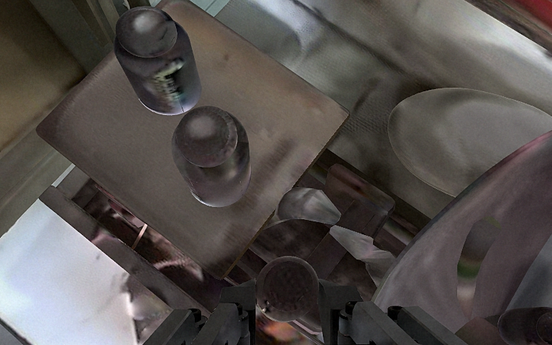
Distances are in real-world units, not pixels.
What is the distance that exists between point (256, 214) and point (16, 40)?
1085 millimetres

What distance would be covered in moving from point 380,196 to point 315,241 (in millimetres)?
153

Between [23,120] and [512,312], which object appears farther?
[23,120]

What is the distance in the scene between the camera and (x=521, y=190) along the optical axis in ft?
1.17

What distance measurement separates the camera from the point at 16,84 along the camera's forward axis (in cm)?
128.8

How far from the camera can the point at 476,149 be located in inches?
18.24

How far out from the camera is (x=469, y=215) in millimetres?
340

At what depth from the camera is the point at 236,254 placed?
366 millimetres

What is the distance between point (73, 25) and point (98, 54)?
0.446 ft

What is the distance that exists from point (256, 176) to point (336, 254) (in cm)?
9.1

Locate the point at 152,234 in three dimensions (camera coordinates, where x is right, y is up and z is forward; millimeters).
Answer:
(-131, -66, 544)

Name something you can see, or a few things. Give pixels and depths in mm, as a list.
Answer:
- small round-topped cylinder [286, 290]: 197 mm

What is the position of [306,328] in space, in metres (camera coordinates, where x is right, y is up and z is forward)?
(0.028, -0.142, 0.467)

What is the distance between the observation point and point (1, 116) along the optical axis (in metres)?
1.31

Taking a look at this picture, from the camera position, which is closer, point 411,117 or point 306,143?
point 306,143

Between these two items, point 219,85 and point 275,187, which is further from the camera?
point 219,85

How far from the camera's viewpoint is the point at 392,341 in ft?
0.41

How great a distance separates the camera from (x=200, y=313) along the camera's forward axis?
15.7 centimetres
